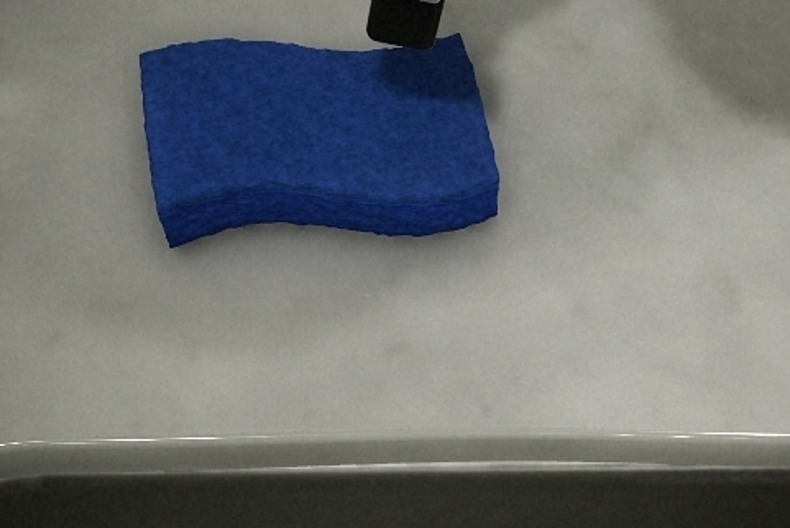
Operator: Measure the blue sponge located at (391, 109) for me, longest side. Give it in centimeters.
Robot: A ruler laid along the blue sponge located at (391, 109) would read about 11.0 cm.
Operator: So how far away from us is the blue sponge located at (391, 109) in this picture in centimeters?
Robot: In camera coordinates, the blue sponge located at (391, 109) has a depth of 39.5 cm.
